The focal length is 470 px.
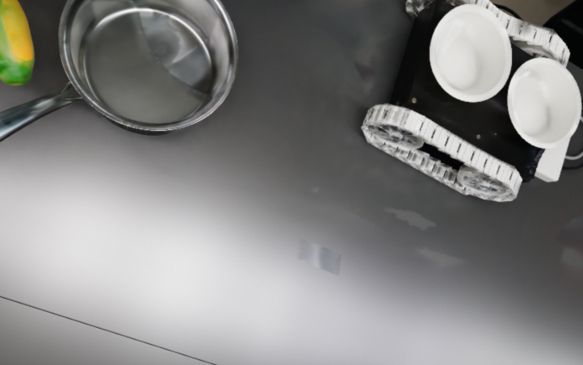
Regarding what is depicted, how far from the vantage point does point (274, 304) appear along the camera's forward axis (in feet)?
1.956

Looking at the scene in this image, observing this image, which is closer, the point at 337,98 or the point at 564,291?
the point at 337,98

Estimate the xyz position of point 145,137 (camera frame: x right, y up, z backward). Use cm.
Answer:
(-17.7, 5.4, -56.6)

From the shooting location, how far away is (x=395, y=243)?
657 mm

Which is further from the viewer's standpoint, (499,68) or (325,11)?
(325,11)

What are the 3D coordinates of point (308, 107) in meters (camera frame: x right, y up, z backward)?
(0.023, 0.099, -0.634)

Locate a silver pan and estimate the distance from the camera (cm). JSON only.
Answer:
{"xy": [120, 53], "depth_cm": 56.3}

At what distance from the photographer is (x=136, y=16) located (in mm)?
573

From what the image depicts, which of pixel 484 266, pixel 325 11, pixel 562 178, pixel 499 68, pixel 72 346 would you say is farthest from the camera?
pixel 562 178

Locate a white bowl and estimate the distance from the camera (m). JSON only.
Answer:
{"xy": [464, 35], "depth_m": 0.624}

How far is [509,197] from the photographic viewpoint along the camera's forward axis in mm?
650

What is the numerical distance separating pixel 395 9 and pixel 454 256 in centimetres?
36.7

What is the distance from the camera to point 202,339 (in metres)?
0.564

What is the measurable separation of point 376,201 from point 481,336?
0.262 meters

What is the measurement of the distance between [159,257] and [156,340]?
0.327 ft

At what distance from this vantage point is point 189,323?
56.1 cm

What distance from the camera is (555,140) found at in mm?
620

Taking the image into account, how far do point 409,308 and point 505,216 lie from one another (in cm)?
21.2

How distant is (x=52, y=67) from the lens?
1.775 feet
